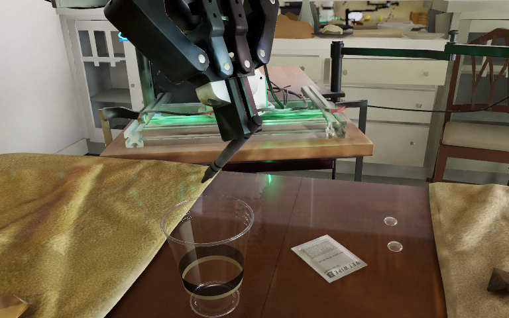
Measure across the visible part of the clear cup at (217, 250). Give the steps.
True size ≈ 12.6 cm
Opposite edges: (197, 196), (238, 302)
Size in pixels = sqrt((238 - 197)^2 + (302 - 196)^2) = 114 px
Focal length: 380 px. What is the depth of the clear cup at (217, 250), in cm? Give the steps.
Depth = focal length * true size / size in pixels = 380 * 12.6 / 114 = 42.0 cm
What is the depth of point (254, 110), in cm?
25.1
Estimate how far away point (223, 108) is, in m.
0.248
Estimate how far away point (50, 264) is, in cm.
48.4
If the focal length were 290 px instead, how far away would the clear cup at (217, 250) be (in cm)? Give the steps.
Depth = focal length * true size / size in pixels = 290 * 12.6 / 114 = 32.1 cm
